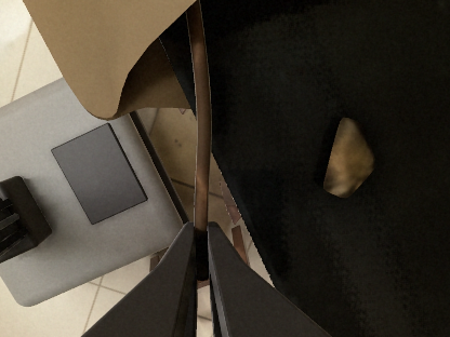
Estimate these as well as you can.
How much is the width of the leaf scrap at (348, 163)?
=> 0.015 m
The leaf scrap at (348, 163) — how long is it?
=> 0.024 m
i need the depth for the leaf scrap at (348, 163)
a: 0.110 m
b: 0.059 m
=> a
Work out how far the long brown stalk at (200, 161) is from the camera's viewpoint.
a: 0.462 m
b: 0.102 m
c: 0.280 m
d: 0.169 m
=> b
